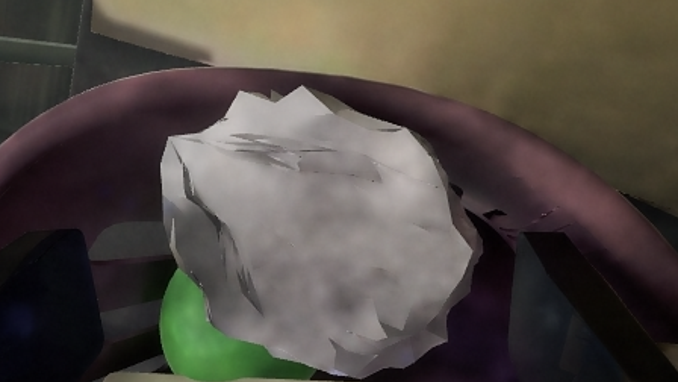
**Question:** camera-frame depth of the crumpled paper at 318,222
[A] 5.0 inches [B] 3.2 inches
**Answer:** [B]

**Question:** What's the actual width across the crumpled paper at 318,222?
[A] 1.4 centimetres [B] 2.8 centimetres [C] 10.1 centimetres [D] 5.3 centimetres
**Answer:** [D]

